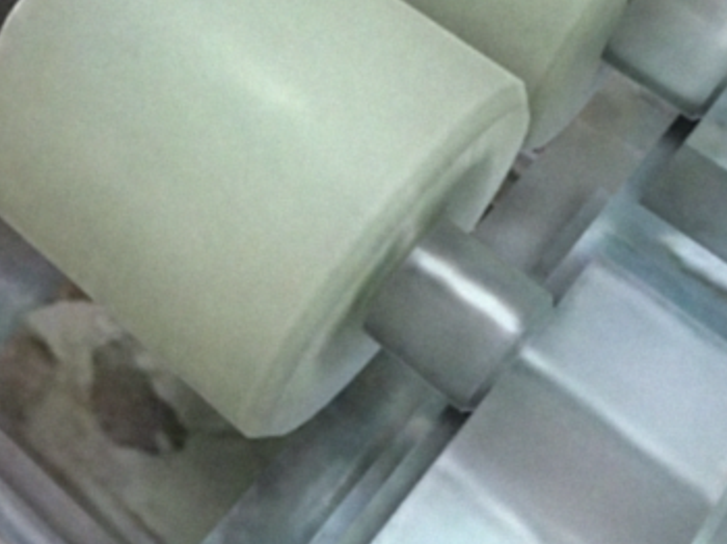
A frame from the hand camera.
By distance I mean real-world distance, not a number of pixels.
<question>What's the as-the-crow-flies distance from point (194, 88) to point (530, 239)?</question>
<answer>202 mm</answer>
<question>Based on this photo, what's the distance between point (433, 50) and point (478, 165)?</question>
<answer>18 mm</answer>
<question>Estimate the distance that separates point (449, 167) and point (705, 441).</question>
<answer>53 mm</answer>
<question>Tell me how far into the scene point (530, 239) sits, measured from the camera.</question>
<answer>294 mm</answer>
